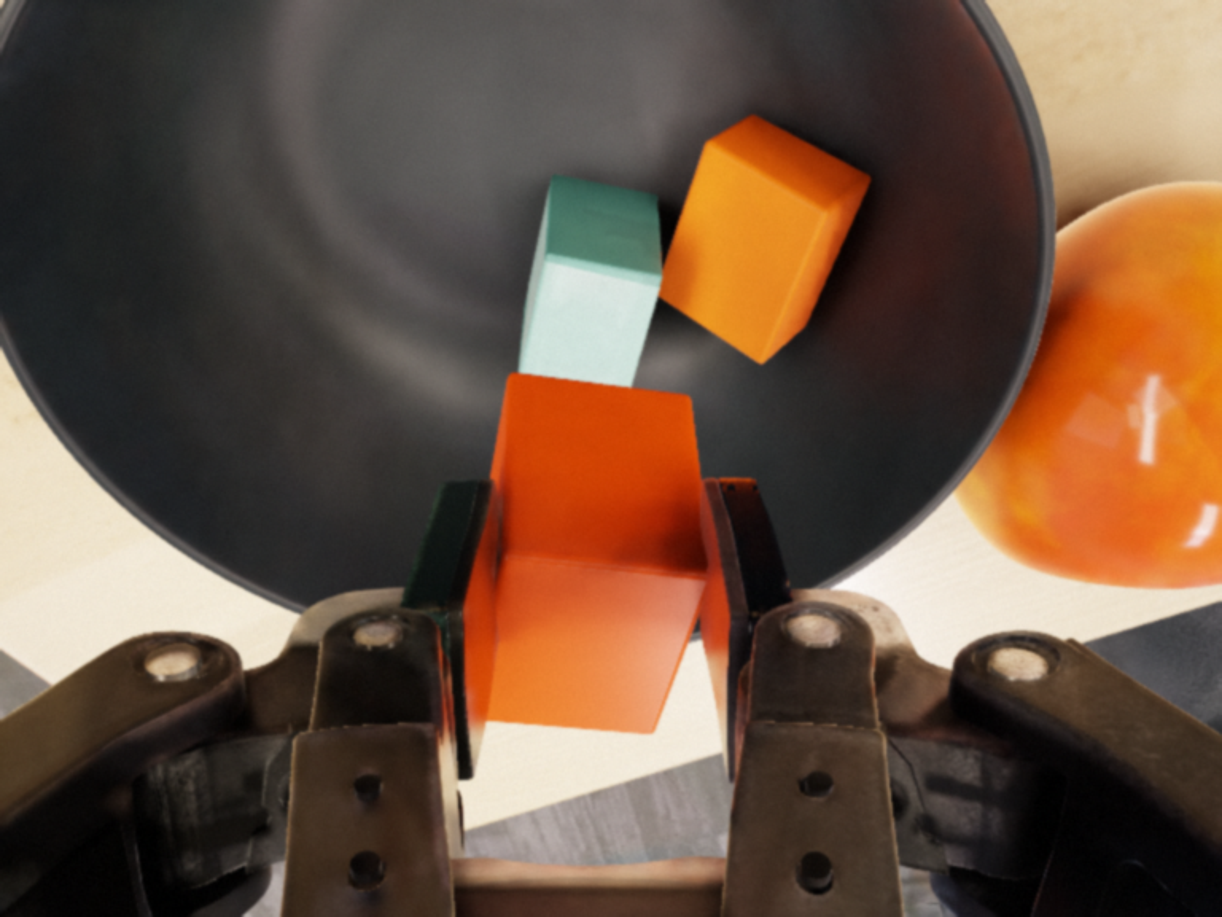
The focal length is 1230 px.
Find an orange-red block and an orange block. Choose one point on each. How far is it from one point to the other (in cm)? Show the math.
Orange-red block: at (635, 554), depth ≈ 15.7 cm
Orange block: at (727, 228), depth ≈ 23.5 cm
Gap across the image ≈ 5.9 cm
Depth gap = 23.5 - 15.7 = 7.8 cm
Distance = √(gap across the image² + depth gap²) = √(5.9² + 7.8²) = 9.8 cm
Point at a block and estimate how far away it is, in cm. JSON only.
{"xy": [599, 290], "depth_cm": 23.0}
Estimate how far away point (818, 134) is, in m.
0.238
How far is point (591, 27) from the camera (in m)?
0.229
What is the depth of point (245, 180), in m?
0.245
